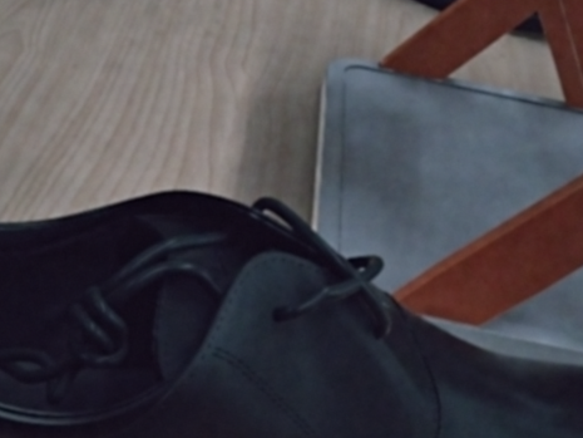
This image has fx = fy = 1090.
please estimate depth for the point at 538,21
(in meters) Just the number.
0.753

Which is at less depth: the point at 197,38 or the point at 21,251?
point at 21,251

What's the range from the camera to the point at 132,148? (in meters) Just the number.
0.527

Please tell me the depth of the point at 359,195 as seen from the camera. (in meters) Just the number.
0.512

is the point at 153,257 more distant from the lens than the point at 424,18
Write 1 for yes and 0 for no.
0

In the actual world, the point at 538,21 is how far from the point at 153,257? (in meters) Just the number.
0.536

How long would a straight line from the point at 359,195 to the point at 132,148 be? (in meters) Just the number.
0.111

